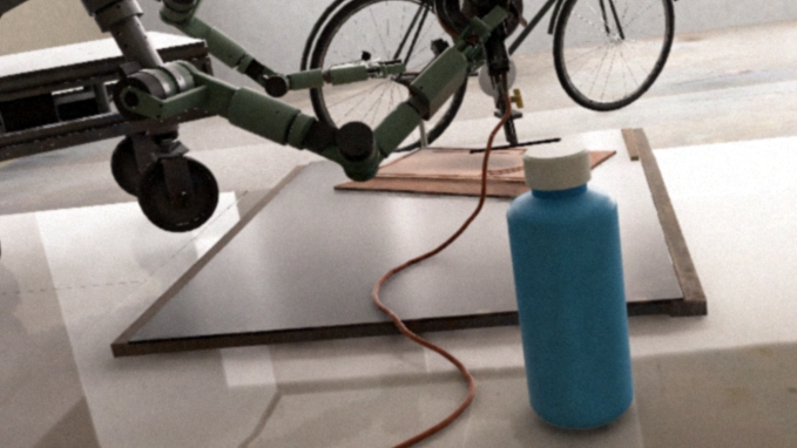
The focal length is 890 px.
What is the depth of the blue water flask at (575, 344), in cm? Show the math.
True span ~ 24.8 cm
Edge pixels: (559, 190), (585, 428)
Apparent span = sqrt((585 - 559)**2 + (428 - 190)**2) = 239 px
Distance from the camera = focal length * true span / apparent span = 890 * 24.8 / 239 = 92.4 cm
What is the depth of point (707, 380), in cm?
97.8
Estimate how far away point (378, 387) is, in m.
1.061
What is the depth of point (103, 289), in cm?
153.3
